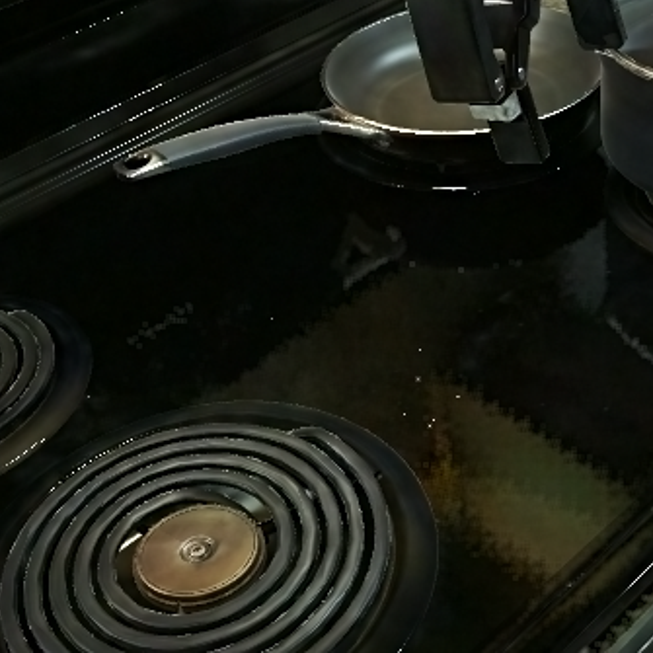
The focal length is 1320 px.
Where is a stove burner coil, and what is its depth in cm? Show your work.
Pixel: (178, 568)
Edges: (17, 537), (389, 537)
Apparent size = 389 - 17 = 372 px
Physical size ~ 18.9 cm
Depth = focal length * physical size / apparent size = 1320 * 18.9 / 372 = 67.1 cm
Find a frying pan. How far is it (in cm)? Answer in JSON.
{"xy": [371, 57], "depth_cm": 103.9}
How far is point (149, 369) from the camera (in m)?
0.791
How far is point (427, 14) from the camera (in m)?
0.498
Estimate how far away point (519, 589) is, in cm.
62.2
